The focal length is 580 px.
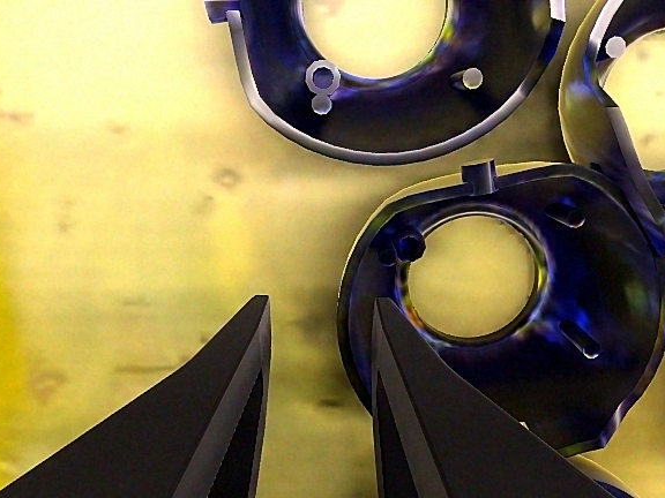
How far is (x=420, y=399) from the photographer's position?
0.239 ft

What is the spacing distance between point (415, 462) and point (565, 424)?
0.207 ft

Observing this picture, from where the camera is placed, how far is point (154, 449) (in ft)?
0.201

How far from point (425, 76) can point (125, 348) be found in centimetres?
10.1

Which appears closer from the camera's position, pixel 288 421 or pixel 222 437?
pixel 222 437

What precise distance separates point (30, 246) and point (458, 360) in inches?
4.33

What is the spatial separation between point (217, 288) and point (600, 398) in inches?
3.65

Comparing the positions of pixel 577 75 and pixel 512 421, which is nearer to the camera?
pixel 512 421

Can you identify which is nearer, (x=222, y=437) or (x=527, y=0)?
(x=222, y=437)

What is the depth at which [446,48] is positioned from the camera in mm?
131

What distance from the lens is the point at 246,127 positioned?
0.138 metres

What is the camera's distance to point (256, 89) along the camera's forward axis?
10.6cm

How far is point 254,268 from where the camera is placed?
5.75 inches

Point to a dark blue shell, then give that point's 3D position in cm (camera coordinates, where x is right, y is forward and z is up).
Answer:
[461, 85], at (2.6, 11.6, 3.3)

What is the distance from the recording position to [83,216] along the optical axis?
5.66 inches

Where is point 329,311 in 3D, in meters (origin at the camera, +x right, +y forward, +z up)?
(-0.001, 0.149, -0.016)

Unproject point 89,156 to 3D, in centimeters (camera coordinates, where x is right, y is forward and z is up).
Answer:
(-5.8, 14.0, 2.2)

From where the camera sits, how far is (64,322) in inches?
5.90
